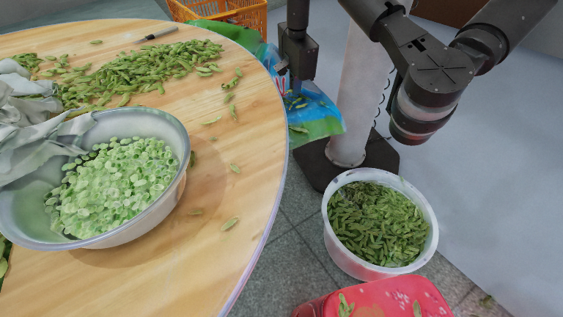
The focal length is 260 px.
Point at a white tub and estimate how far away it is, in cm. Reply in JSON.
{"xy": [341, 260], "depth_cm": 96.1}
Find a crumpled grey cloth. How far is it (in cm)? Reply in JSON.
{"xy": [27, 130], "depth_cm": 37.2}
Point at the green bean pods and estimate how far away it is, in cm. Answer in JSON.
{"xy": [343, 301], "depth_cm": 56.5}
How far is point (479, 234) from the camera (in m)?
1.120
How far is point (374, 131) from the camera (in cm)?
148.0
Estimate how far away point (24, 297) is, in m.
0.329
